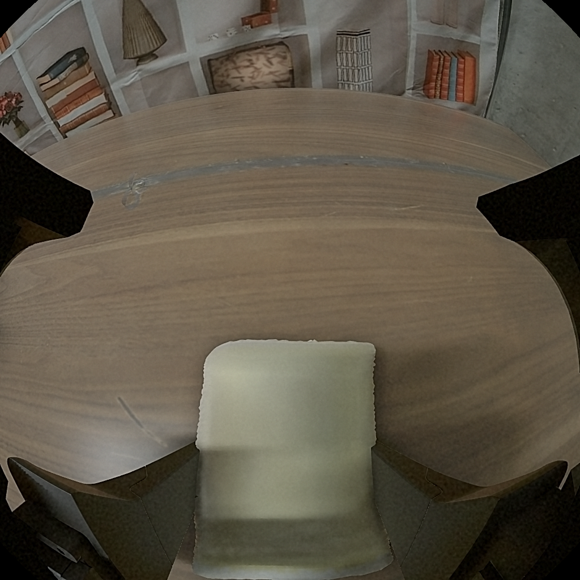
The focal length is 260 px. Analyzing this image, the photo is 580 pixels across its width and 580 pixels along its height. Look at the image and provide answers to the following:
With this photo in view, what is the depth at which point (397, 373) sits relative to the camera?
119 mm

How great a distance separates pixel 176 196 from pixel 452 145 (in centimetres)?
32.4

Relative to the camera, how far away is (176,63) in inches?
11.20

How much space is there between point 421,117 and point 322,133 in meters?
0.195

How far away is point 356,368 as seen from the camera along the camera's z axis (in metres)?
0.101

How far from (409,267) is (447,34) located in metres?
0.509

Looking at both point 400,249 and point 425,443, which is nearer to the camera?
point 425,443

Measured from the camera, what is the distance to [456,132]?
287 millimetres

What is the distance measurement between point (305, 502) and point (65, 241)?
0.253m

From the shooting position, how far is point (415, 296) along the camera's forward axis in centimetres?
14.2

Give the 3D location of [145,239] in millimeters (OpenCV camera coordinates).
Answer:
(-102, -36, 166)

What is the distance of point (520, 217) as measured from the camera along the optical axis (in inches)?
0.49

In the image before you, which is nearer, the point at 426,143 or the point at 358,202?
the point at 358,202

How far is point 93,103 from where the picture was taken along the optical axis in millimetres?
299

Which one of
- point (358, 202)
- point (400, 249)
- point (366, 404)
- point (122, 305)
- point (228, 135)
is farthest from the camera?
point (228, 135)

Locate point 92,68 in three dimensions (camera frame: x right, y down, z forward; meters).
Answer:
(-0.336, -0.376, 0.242)

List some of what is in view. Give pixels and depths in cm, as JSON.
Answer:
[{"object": "cream sponge", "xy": [265, 513], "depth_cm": 7.4}]

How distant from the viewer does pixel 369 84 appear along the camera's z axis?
0.361 m
